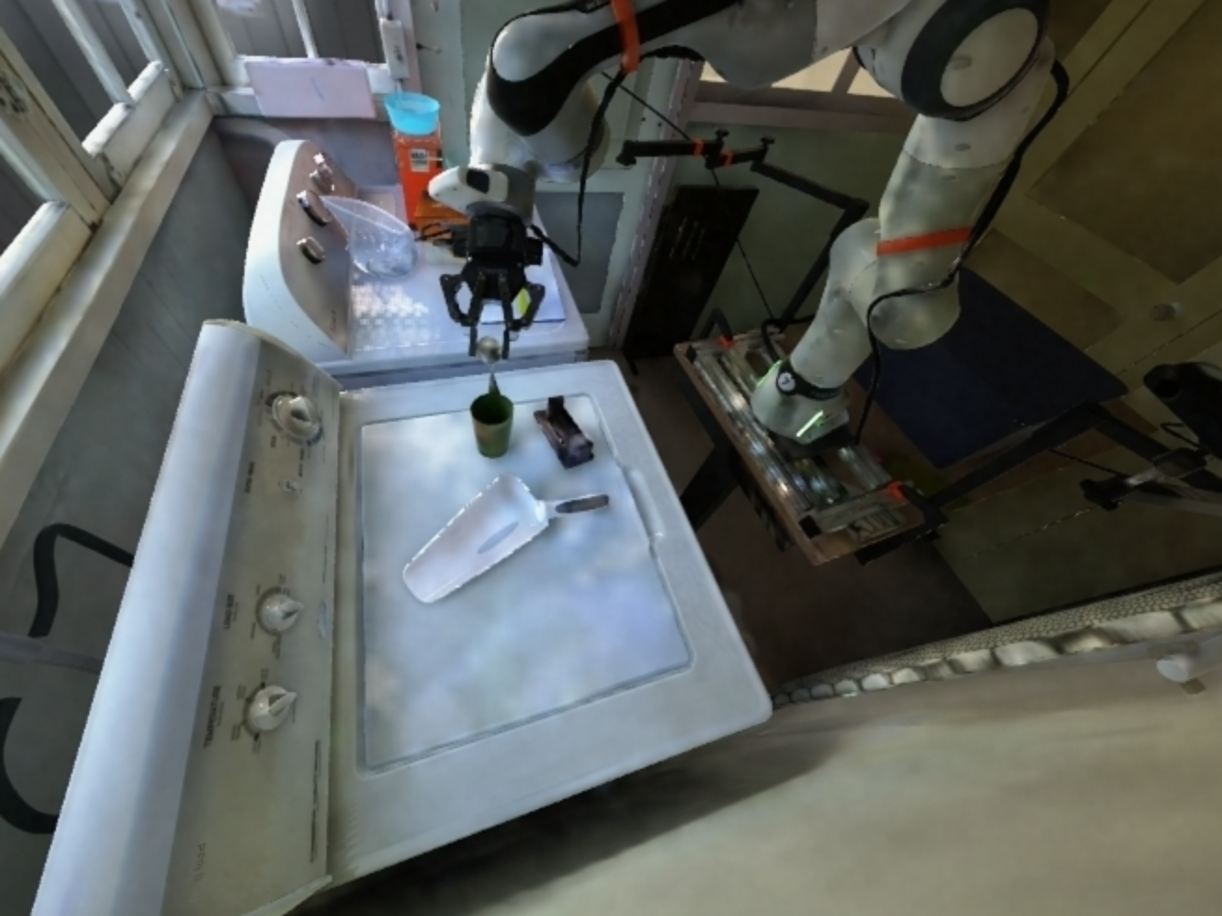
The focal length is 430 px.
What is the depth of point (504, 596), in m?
0.618
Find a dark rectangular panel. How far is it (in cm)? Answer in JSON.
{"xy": [674, 312], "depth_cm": 208.1}
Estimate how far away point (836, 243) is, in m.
0.737
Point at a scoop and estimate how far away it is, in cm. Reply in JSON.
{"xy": [443, 551], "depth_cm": 63.0}
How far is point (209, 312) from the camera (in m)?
1.009
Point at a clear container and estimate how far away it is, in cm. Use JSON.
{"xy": [374, 228], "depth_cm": 101.1}
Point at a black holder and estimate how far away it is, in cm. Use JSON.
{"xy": [577, 454], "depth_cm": 74.6}
